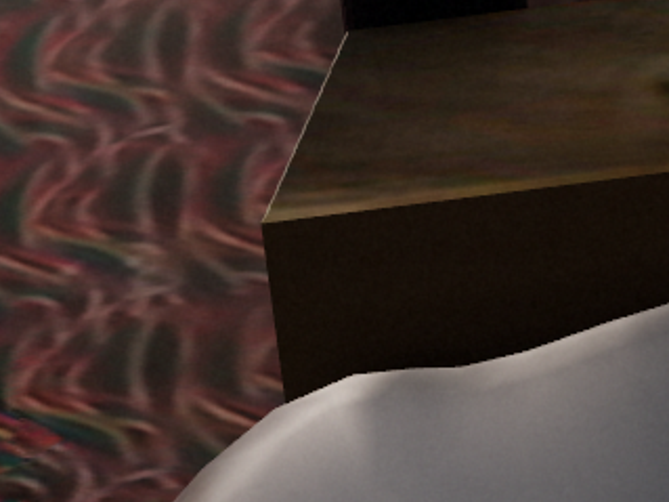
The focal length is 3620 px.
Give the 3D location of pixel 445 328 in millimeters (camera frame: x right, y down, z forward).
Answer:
(35, 25, 1150)

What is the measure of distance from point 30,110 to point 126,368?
0.556 feet

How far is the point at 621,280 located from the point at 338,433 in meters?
0.143

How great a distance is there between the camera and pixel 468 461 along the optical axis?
3.328 ft

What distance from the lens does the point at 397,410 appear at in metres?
1.055

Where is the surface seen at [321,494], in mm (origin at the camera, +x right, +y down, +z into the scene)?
(-4, 68, 1010)

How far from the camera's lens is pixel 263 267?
1.300 m

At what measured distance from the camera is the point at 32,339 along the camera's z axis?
4.198ft

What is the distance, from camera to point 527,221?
112.8 centimetres

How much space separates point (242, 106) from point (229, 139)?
0.022 m

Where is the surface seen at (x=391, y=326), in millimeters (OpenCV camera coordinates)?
(18, 24, 1148)

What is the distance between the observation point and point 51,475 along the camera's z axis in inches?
47.99

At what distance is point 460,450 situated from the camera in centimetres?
102.2

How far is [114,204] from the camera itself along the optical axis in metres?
1.339

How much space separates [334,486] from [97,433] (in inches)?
9.32

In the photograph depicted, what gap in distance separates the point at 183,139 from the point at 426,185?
260mm

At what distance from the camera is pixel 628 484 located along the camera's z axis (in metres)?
0.990
